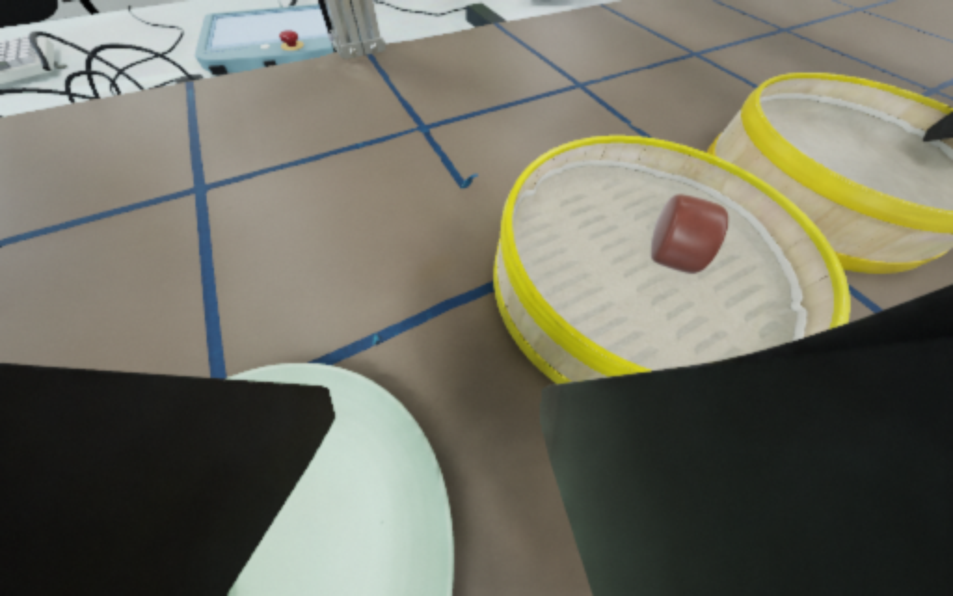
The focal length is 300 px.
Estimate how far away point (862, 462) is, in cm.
1.6
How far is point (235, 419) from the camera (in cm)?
5.2
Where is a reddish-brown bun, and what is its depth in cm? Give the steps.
Position in the image: (689, 222)
Endpoints: (677, 269), (701, 197)
Apparent size = √((701 - 677)² + (269 - 197)²) = 76 px
Real size ≈ 5.4 cm
Depth = focal length × real size / apparent size = 300 × 5.4 / 76 = 21.3 cm
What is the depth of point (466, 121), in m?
0.37
